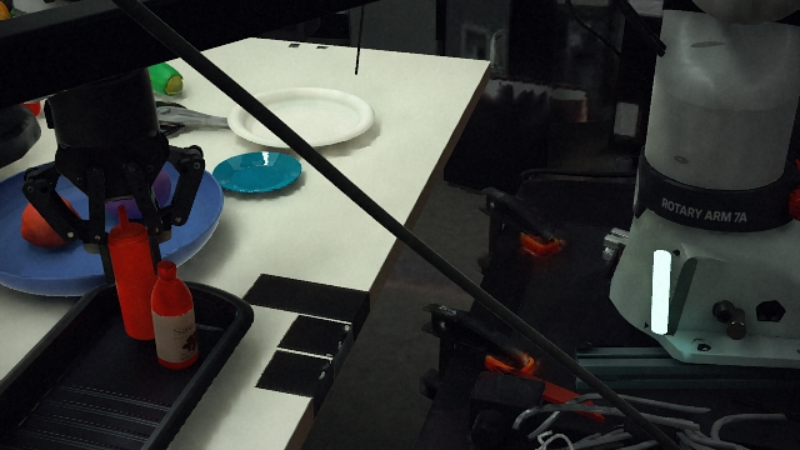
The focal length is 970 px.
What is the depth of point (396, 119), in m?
1.21
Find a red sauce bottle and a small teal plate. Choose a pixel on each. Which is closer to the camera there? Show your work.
Red sauce bottle: pixel (180, 353), depth ≈ 77.0 cm
Small teal plate: pixel (260, 178), depth ≈ 106.9 cm
Depths: 77.0 < 106.9
Closer to the camera: red sauce bottle
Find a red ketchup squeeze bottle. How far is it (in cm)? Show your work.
Position in the image: (126, 236)
Opposite edges: (115, 276), (153, 269)
Apparent size = √((153 − 115)² + (276 − 269)²) = 39 px
Actual size ≈ 3.0 cm
Distance from the camera = focal length × actual size / apparent size = 970 × 3.0 / 39 = 74.6 cm
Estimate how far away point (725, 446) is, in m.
0.71
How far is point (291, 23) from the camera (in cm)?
33.5
